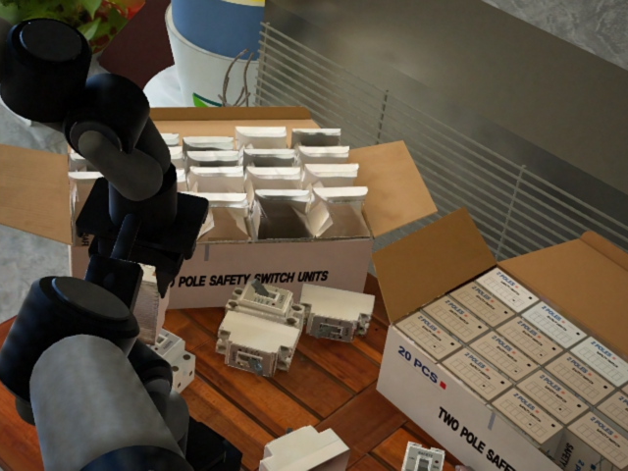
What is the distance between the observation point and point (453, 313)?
108.6cm

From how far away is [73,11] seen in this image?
7.352ft

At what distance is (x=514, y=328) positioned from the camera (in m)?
1.080

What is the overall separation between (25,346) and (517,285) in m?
0.672

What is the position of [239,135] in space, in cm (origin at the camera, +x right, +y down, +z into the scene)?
(-8.6, -11.5, 125.0)

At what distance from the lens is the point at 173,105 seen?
1.968 m

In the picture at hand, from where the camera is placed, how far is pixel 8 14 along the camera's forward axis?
7.340 feet

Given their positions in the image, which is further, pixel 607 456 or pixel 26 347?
pixel 607 456

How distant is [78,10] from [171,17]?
0.454 m

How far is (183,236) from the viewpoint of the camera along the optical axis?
3.000ft

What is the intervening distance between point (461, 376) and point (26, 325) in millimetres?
540

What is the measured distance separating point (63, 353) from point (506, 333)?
0.621 meters

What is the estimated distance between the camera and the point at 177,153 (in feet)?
3.903

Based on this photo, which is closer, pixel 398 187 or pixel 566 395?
pixel 566 395

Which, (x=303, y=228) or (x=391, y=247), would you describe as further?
(x=303, y=228)

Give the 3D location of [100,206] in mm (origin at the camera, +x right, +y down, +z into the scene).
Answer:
(-184, -25, 929)

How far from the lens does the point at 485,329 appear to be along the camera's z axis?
1073 millimetres
